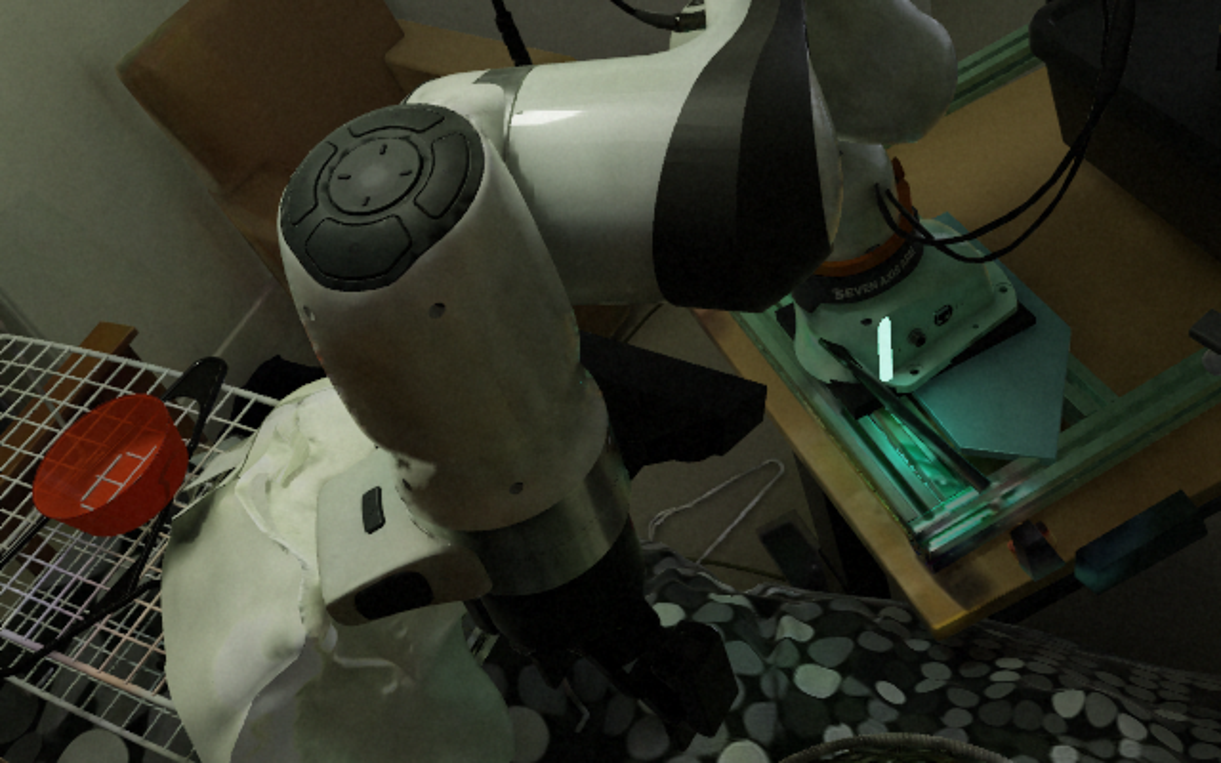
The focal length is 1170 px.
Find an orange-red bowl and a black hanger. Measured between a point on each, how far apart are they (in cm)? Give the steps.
Orange-red bowl: pixel (60, 468), depth ≈ 92.6 cm
Black hanger: pixel (117, 599), depth ≈ 85.1 cm
Gap in the image plane ≈ 11.9 cm
Depth gap = 92.6 - 85.1 = 7.5 cm
Distance = sqrt(gap in the image plane^2 + depth gap^2) = sqrt(11.9^2 + 7.5^2) = 14.1 cm
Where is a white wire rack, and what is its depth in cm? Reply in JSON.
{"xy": [163, 752], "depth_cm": 98.4}
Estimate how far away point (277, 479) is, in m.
0.796
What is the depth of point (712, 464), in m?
2.236
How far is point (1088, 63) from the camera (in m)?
1.141
